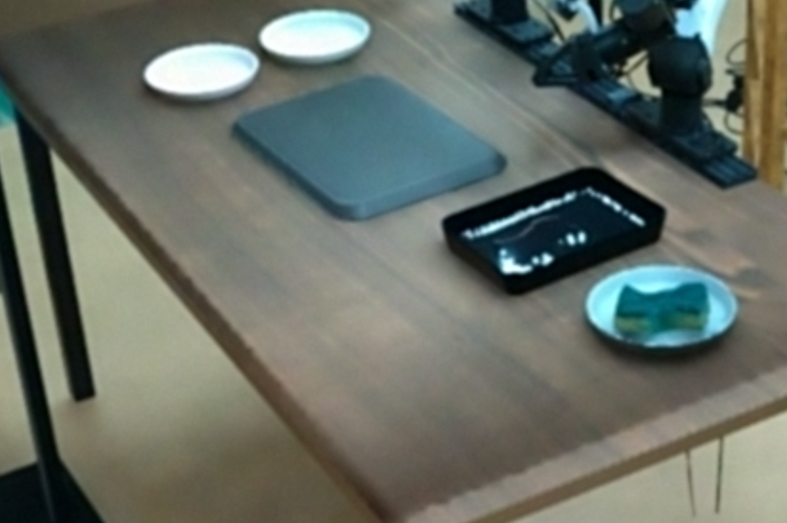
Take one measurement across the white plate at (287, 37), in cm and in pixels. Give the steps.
True size ≈ 18.3 cm
Edge pixels: (260, 37), (366, 37)
Apparent size = 366 - 260 = 106 px
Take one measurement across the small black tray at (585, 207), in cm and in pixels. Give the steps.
True size ≈ 27.8 cm
Edge pixels: (464, 262), (647, 196)
Apparent size = √((647 - 464)² + (262 - 196)²) = 195 px
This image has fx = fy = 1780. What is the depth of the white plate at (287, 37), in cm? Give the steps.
Distance from the camera = focal length × true size / apparent size = 1780 × 18.3 / 106 = 307.3 cm
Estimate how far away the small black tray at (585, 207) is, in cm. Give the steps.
Distance from the camera = focal length × true size / apparent size = 1780 × 27.8 / 195 = 253.8 cm
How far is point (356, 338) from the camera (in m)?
2.27
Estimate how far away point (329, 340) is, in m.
2.27
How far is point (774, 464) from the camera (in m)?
3.22
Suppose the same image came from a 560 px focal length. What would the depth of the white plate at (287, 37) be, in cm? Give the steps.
Distance from the camera = focal length × true size / apparent size = 560 × 18.3 / 106 = 96.7 cm
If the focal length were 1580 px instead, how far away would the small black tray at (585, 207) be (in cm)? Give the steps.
Distance from the camera = focal length × true size / apparent size = 1580 × 27.8 / 195 = 225.3 cm
